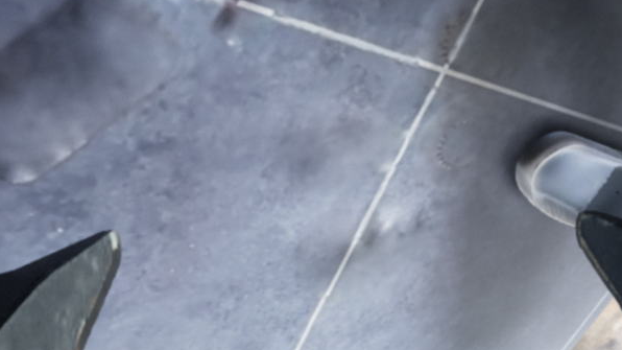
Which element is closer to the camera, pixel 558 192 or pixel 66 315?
pixel 66 315

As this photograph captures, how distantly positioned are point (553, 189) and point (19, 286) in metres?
0.593

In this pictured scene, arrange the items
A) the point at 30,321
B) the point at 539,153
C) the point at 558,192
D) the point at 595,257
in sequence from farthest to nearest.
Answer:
the point at 558,192, the point at 539,153, the point at 595,257, the point at 30,321

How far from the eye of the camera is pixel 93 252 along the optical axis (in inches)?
4.42

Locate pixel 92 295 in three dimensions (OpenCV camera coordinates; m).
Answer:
(-0.041, 0.023, 0.111)

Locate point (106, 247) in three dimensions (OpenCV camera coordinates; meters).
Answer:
(-0.041, 0.015, 0.119)

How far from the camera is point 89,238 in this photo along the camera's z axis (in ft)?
0.385

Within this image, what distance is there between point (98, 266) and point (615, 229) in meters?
0.099

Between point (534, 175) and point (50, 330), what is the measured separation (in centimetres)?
54.7

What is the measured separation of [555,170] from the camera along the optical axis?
1.933 ft

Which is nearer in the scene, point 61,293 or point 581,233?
point 61,293

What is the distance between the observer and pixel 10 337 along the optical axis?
0.268ft

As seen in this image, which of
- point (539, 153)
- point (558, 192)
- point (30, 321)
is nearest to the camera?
point (30, 321)

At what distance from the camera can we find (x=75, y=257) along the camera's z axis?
10.4 cm

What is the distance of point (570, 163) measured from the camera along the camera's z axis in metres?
0.590

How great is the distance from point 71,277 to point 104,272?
0.051ft

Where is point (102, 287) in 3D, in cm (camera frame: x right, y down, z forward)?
(-4.1, 2.2, 11.6)

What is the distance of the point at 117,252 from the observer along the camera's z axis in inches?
4.93

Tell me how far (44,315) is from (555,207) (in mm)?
605

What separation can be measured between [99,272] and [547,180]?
555 mm

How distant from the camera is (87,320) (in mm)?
108

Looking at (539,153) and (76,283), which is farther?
(539,153)

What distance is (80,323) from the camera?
0.345 feet
